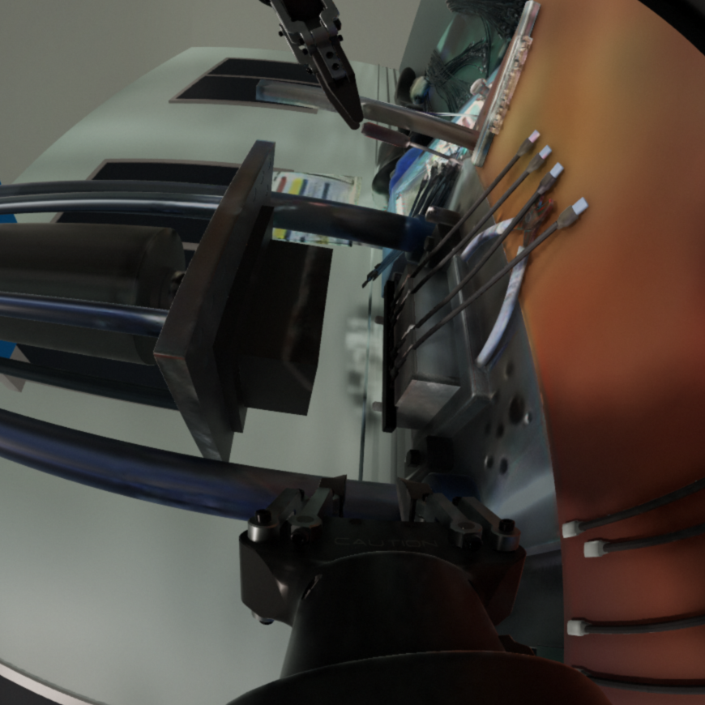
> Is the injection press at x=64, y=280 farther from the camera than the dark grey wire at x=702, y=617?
Yes
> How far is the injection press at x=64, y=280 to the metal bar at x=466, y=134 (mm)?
Around 429 millimeters
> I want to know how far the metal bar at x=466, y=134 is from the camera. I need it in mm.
Around 361 millimeters
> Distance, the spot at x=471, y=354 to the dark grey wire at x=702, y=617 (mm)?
Around 265 millimeters
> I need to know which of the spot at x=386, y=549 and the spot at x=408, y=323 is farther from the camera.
The spot at x=408, y=323
